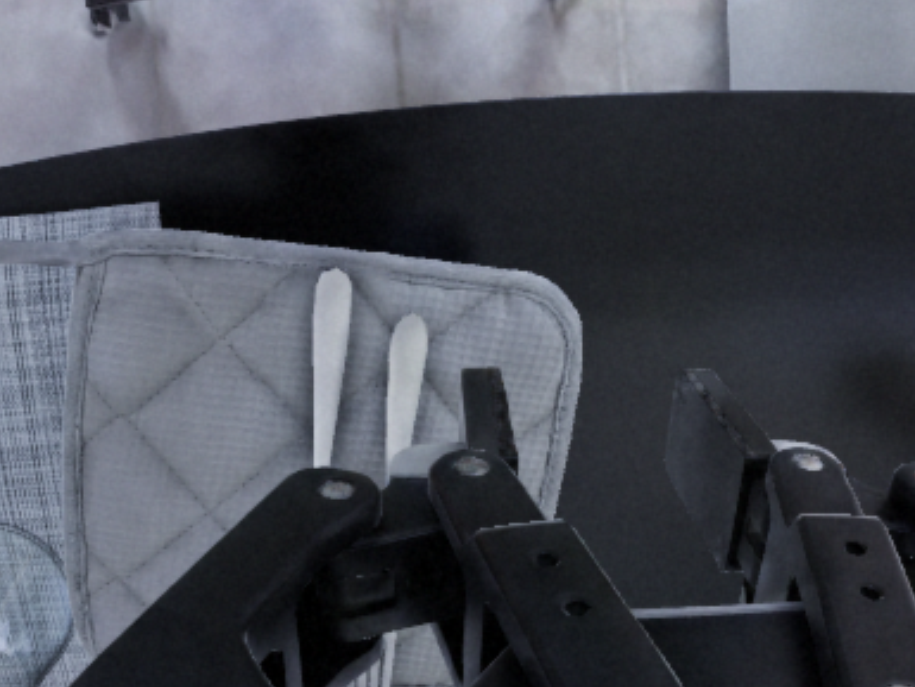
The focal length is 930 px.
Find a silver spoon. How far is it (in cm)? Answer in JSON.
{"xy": [326, 379], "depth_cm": 35.2}
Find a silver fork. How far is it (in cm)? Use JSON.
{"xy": [402, 336], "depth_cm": 35.7}
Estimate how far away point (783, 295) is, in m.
0.513
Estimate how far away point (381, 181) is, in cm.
45.5
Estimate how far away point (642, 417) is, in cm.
52.3
